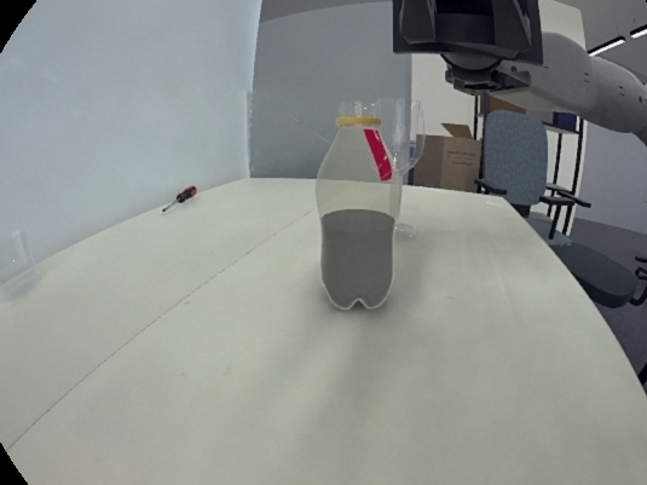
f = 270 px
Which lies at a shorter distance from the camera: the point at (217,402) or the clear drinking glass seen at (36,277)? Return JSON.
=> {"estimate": "point at (217,402)"}
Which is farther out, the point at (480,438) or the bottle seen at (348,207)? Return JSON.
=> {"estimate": "bottle seen at (348,207)"}
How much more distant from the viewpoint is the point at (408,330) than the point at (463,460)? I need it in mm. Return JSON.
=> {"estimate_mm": 95}
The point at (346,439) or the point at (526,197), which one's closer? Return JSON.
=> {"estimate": "point at (346,439)"}
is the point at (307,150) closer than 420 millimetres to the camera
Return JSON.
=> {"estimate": false}
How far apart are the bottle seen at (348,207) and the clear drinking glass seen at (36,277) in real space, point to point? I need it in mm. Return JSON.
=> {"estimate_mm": 450}
